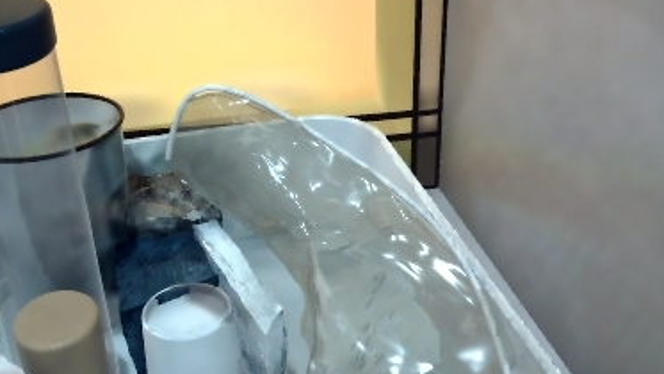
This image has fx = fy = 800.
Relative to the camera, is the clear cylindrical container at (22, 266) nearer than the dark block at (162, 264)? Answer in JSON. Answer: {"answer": true}
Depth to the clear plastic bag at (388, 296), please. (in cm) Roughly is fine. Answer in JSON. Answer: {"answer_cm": 33}
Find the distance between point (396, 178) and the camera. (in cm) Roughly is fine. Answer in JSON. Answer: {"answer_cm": 45}
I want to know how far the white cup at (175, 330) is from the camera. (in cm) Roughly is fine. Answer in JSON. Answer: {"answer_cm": 37}
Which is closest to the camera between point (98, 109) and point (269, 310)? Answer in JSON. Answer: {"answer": "point (269, 310)"}
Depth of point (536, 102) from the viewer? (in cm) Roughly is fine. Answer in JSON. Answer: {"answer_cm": 42}
